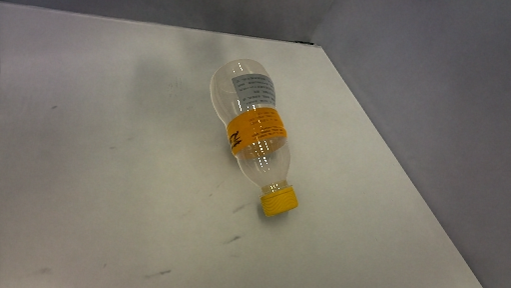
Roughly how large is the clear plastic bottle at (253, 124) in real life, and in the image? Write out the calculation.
Physical size ≈ 12.9 cm
Edge pixels: (232, 61), (277, 195)
Size in the image = √((277 - 232)² + (195 - 61)²) = 141 px
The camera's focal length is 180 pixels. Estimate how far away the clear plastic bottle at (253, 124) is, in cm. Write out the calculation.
Depth = focal length · physical size / size in the image = 180 · 12.9 / 141 = 16.5 cm
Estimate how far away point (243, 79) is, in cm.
16.6
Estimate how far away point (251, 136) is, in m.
0.155
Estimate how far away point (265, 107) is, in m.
0.167
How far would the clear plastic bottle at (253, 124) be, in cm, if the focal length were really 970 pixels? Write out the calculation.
Depth = focal length · physical size / size in the image = 970 · 12.9 / 141 = 88.7 cm
